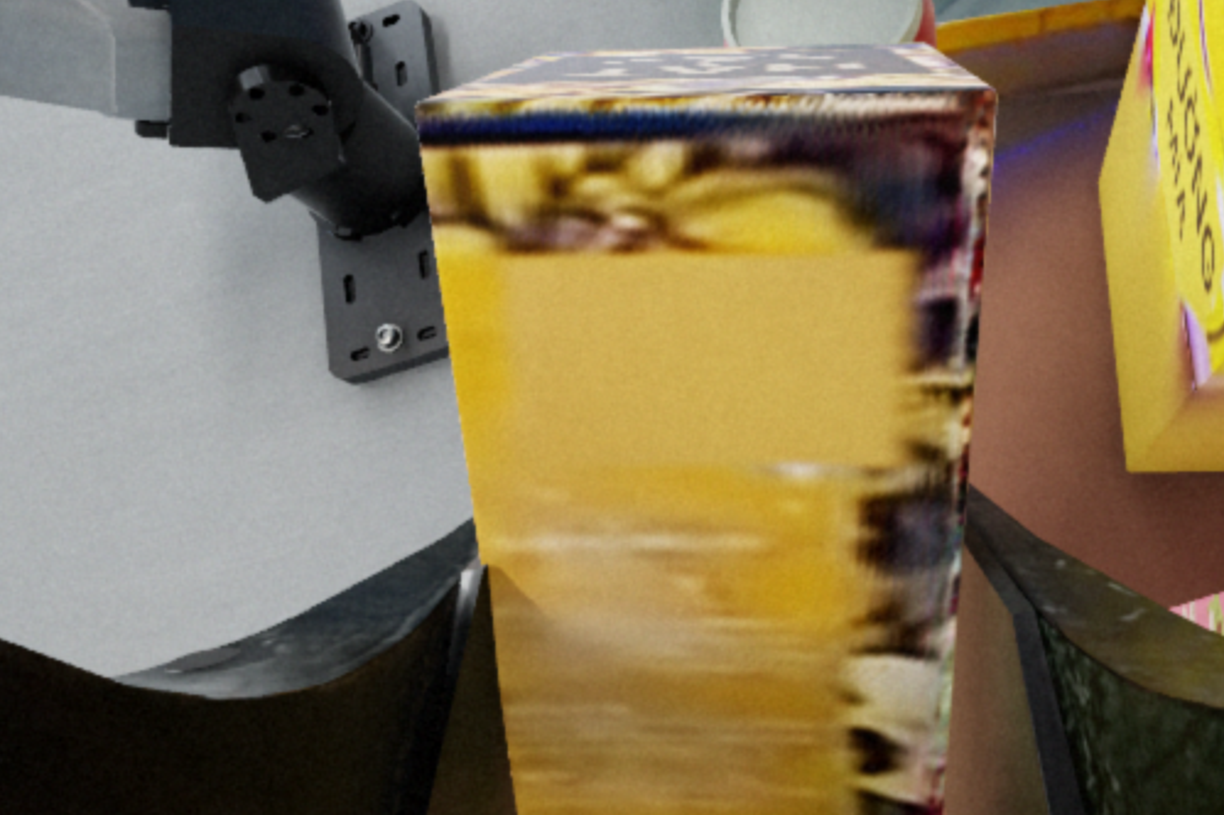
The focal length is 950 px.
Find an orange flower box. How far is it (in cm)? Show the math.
Position in the image: (675, 347)
Opposite edges: (473, 516), (963, 523)
Size in the image = √((963 − 473)² + (523 − 516)²) = 490 px
Actual size ≈ 4.9 cm
Distance from the camera = focal length × actual size / size in the image = 950 × 4.9 / 490 = 9.5 cm
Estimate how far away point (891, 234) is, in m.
0.083
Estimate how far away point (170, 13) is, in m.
0.318
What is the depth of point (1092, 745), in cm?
7.7
